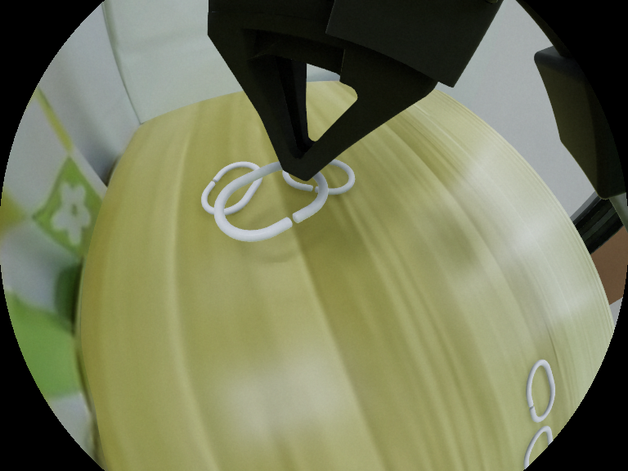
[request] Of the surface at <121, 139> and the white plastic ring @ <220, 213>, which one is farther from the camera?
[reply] surface at <121, 139>
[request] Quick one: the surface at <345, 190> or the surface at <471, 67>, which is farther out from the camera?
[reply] surface at <471, 67>
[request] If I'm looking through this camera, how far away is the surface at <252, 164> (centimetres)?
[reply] 15.9
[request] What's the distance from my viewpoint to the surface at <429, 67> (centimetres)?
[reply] 1.9
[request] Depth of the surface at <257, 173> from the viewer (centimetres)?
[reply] 10.1
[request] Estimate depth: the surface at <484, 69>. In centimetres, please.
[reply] 33.6
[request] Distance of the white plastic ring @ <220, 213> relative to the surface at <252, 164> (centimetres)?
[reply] 8.7
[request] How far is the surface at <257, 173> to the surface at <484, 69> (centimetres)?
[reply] 69.2
